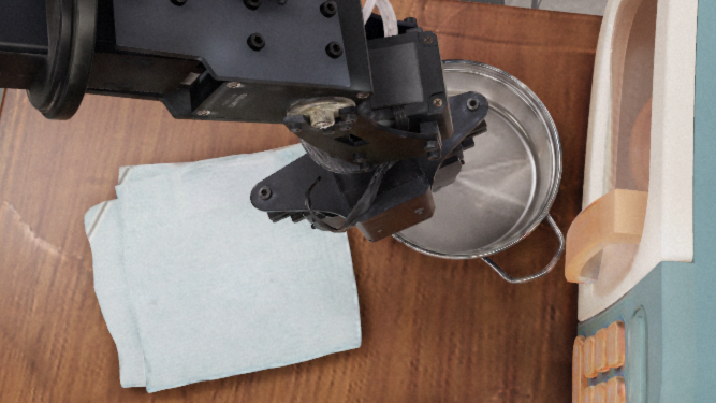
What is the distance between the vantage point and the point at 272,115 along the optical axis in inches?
11.58

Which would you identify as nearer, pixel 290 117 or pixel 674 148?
pixel 290 117

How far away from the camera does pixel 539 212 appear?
0.471 m

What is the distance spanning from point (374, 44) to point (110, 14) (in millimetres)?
101

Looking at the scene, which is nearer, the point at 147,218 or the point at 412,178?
the point at 412,178

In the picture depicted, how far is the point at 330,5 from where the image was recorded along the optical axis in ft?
0.919

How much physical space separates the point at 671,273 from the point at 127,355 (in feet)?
0.857

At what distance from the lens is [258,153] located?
1.652ft

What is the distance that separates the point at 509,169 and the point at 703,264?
0.177 metres

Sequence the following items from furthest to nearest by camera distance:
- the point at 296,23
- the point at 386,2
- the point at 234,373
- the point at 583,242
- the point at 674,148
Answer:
the point at 234,373, the point at 583,242, the point at 674,148, the point at 386,2, the point at 296,23

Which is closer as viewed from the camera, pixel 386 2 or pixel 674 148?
pixel 386 2

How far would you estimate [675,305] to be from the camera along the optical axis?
0.333 meters

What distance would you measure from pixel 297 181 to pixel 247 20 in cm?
14.2

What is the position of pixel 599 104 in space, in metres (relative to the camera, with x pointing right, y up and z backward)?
(0.120, 0.048, -0.488)

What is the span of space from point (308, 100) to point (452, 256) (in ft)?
0.642

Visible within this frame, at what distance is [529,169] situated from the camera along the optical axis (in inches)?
19.83

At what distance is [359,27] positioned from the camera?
288 mm

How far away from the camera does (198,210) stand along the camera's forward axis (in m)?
0.494

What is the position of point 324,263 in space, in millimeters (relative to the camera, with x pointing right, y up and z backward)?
(-16, -30, -486)

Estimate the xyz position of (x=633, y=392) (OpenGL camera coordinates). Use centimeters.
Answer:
(9.9, -6.9, -35.5)

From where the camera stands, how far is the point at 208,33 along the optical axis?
0.260 meters

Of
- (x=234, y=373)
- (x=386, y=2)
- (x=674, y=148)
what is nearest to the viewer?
(x=386, y=2)

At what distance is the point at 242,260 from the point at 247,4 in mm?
236
